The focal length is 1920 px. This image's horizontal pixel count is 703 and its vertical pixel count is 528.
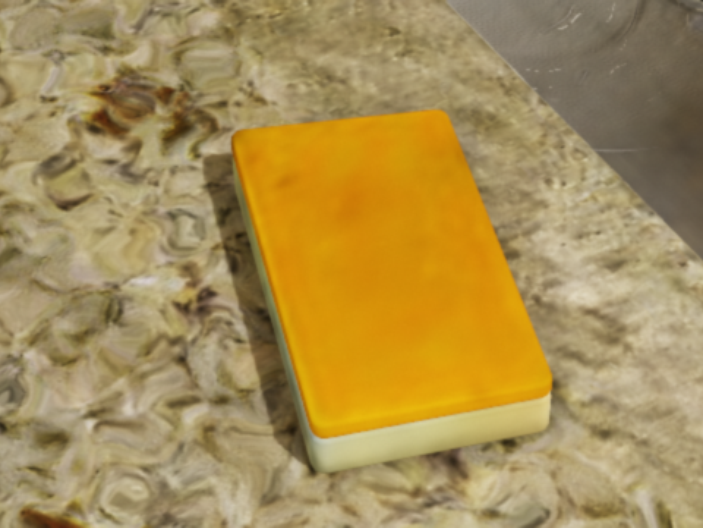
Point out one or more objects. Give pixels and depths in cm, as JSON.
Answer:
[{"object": "orange sponge", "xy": [460, 354], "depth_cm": 53.7}]

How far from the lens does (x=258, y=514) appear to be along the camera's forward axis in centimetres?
52.8

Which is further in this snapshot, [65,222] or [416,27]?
[416,27]

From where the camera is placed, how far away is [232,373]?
56.0 cm

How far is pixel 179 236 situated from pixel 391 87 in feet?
0.312

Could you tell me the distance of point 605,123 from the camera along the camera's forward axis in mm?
852

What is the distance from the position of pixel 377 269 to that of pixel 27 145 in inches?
5.26

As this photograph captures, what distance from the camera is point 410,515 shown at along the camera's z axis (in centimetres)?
52.9

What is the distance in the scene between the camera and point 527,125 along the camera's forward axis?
0.629 metres

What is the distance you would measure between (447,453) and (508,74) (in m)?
0.157

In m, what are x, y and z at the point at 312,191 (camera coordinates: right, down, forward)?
(-0.012, -0.022, 0.576)

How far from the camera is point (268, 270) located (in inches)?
21.88

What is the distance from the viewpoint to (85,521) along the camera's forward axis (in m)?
0.525

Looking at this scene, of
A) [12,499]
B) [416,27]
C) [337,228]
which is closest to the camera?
[12,499]

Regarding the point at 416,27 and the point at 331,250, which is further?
the point at 416,27

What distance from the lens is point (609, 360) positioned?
566mm

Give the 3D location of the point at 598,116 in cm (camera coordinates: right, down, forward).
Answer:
(11.0, -6.6, 85.5)
